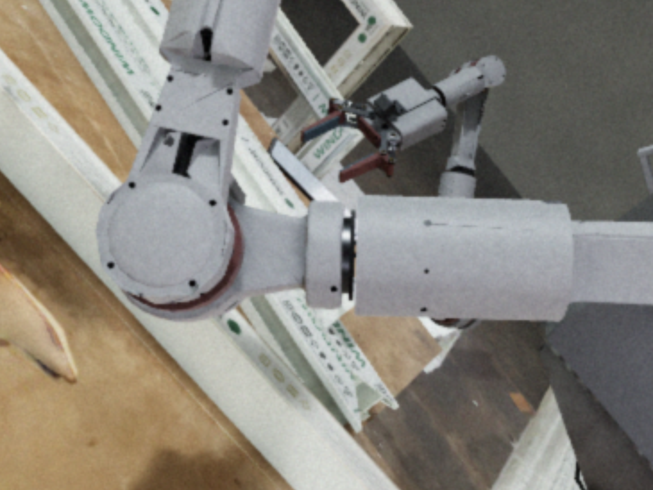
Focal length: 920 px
(1) Check which of the spot at pixel [170, 192] and the spot at pixel [20, 163] is farther from the camera.
Solution: The spot at pixel [20, 163]
(2) which of the spot at pixel [278, 319] and the long white profile at [58, 172] does the camera see from farther away
Solution: The spot at pixel [278, 319]
(3) Depth reading at the spot at pixel [525, 265]?
Solution: 467 millimeters
